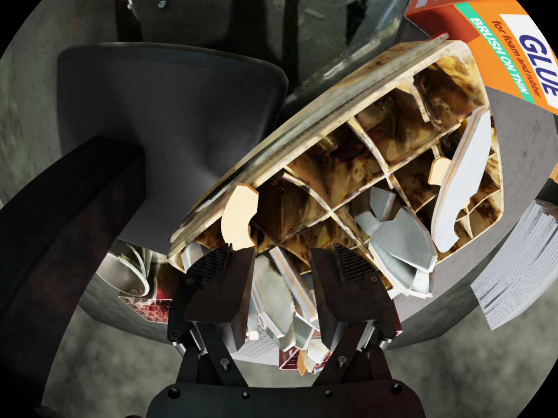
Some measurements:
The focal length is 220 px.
[INFO] depth at the dark brown slab at pixel column 347, row 152: 26.0cm
[INFO] viewer distance to the surface at column 129, row 181: 35.9cm
[INFO] distance from camera to the surface at column 234, row 118: 35.9cm
[INFO] range to the surface at column 480, row 213: 25.6cm
